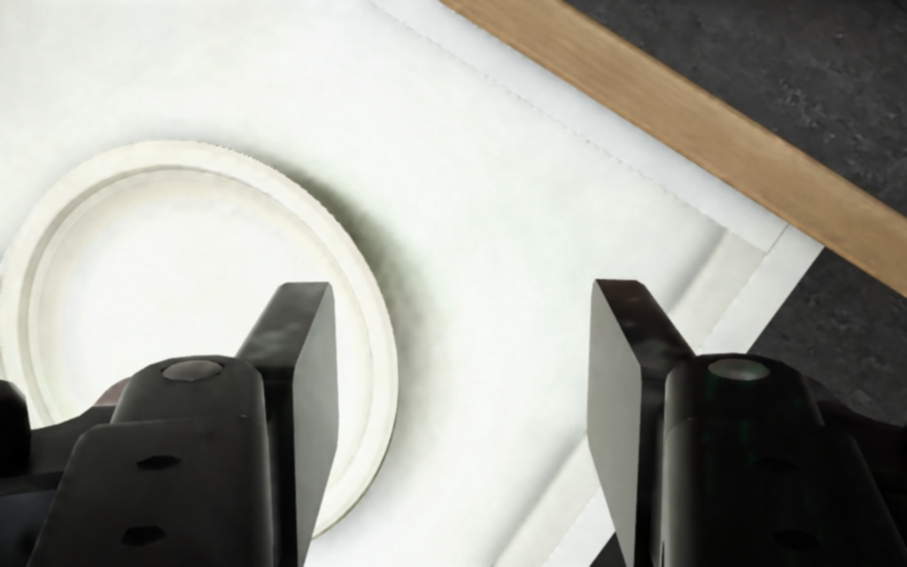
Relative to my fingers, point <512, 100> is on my right.
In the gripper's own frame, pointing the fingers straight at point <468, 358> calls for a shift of 0.5 centimeters right and 9.8 centimeters down.
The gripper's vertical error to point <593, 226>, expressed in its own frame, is 4.0 centimeters down.
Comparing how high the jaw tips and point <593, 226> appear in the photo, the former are lower.
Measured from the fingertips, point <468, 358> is 31.9 centimeters away.
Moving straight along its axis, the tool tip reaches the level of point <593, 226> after 29.7 centimeters.
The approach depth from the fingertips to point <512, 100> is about 30.4 centimeters.
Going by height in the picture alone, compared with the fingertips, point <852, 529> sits lower.
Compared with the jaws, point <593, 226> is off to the right.
